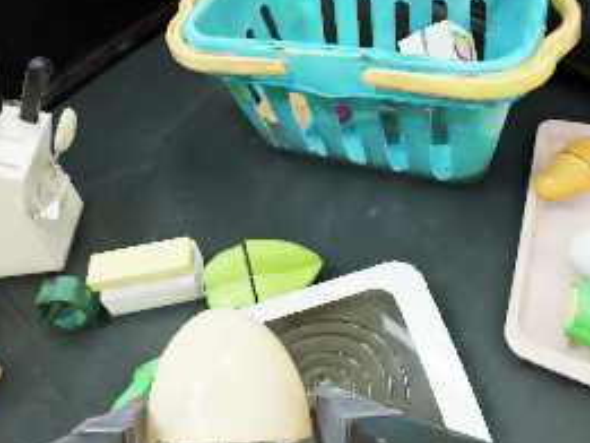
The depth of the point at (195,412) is 12 cm.
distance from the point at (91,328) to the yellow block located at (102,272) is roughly 4 cm
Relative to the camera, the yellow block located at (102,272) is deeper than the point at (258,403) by 26 cm.
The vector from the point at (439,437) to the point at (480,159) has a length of 32 cm.
